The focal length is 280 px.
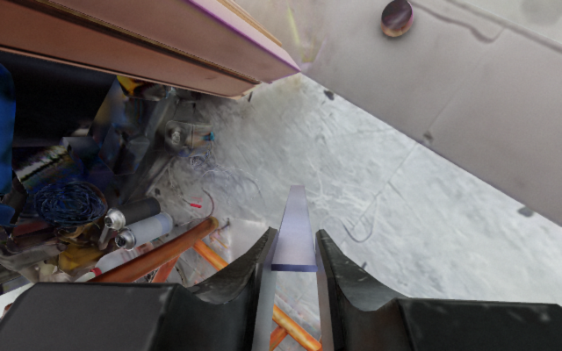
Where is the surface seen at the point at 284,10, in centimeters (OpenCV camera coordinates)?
(0.8, -34.5, 58.3)

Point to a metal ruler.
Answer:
(290, 254)

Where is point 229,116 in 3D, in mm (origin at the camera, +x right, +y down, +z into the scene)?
(-124, -143, 670)

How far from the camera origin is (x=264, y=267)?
0.315ft

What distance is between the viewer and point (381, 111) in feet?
1.768

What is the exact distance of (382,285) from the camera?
0.254 feet

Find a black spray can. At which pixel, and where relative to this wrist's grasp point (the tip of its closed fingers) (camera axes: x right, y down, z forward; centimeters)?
[138, 213], offset (-38.4, 7.4, 59.1)

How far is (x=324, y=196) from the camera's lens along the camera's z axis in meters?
0.608

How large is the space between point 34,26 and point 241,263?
29.5 centimetres

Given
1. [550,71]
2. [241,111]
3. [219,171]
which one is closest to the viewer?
[550,71]

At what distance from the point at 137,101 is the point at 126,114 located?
0.170 ft

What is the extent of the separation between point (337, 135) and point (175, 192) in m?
0.474

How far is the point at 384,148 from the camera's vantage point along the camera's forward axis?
54.7cm

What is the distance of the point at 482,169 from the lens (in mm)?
490

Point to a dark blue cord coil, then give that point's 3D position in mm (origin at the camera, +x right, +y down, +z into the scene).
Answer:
(55, 192), at (-501, 38, 619)

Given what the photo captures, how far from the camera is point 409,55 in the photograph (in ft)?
1.666

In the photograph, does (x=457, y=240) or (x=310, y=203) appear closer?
(x=457, y=240)

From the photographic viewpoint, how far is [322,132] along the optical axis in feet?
1.932

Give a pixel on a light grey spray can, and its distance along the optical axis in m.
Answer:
(162, 220), 0.769 m

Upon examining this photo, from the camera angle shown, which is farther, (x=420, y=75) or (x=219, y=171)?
(x=219, y=171)

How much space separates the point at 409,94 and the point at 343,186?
8.52 inches

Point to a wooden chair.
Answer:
(132, 268)
